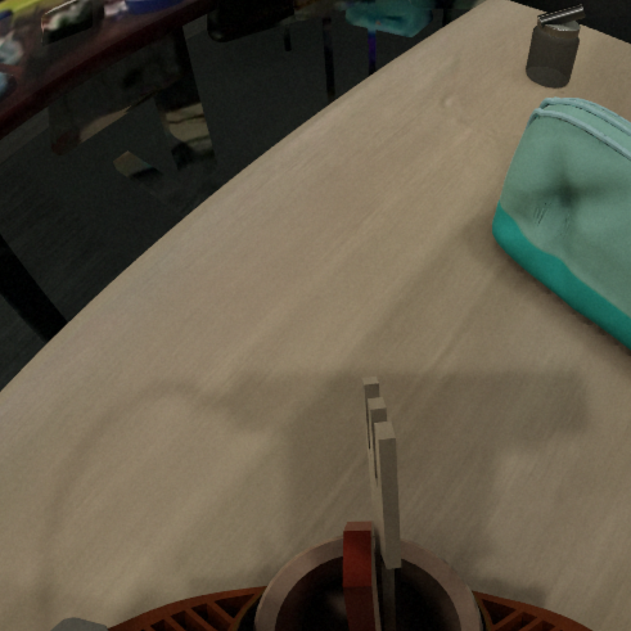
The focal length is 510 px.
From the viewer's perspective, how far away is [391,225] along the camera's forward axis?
0.891 feet

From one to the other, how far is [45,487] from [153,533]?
6.0 cm

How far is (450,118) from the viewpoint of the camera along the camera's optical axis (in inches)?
12.67

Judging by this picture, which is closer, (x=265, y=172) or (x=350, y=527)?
(x=350, y=527)

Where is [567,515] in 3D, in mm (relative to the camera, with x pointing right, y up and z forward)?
(100, -84, 178)

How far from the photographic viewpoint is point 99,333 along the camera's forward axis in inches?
9.88

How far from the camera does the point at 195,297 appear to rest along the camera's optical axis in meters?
0.26

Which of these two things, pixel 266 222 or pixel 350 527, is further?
pixel 266 222

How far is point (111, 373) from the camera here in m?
0.24

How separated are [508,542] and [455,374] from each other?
0.08 m

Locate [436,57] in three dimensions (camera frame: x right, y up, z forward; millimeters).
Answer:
(96, 213, 372)

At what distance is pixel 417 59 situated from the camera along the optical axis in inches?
14.59

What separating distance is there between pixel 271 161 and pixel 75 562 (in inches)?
9.88

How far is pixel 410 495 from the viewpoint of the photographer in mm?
193

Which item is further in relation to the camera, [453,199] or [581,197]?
[453,199]

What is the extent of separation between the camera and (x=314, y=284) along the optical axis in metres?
0.26

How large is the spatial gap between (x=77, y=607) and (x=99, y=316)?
146mm
